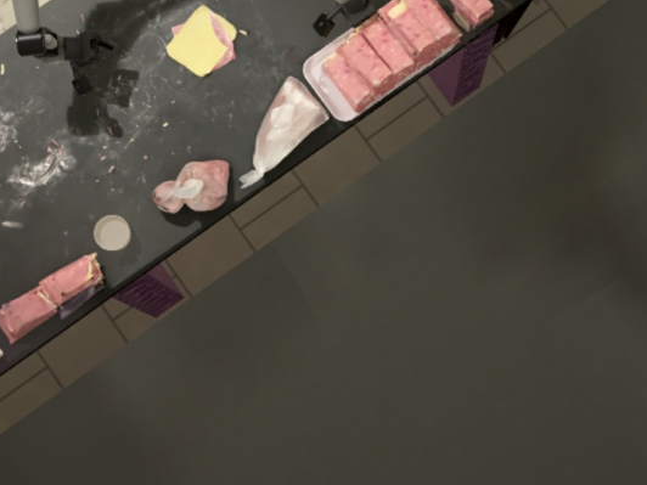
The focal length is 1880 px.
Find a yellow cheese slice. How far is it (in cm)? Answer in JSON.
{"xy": [195, 33], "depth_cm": 453.3}
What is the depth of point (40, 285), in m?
4.418
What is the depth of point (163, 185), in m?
4.407
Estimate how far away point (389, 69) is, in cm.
436.2
